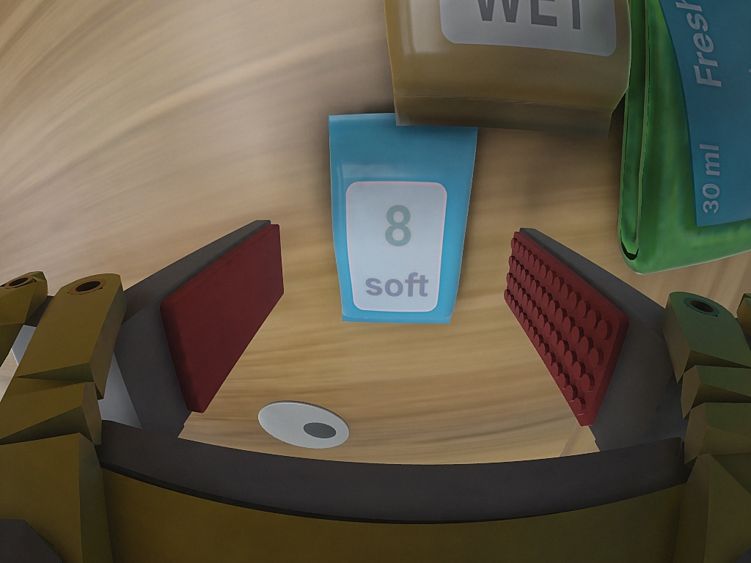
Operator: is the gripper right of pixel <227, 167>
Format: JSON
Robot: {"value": true}
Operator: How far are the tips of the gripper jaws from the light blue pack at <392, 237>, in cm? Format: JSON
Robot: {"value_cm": 2.1}
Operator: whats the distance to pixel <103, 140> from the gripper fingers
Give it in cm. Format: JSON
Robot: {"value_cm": 13.9}
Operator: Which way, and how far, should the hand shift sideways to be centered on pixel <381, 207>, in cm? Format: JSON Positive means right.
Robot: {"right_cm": -0.4}
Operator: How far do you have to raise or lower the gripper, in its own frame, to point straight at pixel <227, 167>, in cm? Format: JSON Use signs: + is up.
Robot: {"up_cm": 2.6}
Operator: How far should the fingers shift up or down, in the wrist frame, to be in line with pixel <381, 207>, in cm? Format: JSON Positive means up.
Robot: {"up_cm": 1.2}
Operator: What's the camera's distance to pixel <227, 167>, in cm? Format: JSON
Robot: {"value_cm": 13.4}
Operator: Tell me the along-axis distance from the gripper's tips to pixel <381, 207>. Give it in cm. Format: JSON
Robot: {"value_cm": 1.8}
